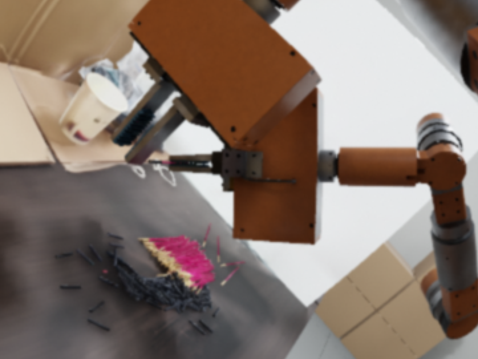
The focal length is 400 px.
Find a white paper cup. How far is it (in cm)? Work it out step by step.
Position in the image: (89, 111)
Endpoints: (75, 95), (106, 126)
Size in the image = √((106 − 75)² + (126 − 95)²) = 44 px
True size ≈ 6.1 cm
Distance = focal length × true size ÷ size in the image = 400 × 6.1 ÷ 44 = 55.5 cm
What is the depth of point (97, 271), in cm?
39.8
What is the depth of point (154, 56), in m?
0.34
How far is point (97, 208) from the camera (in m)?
0.49
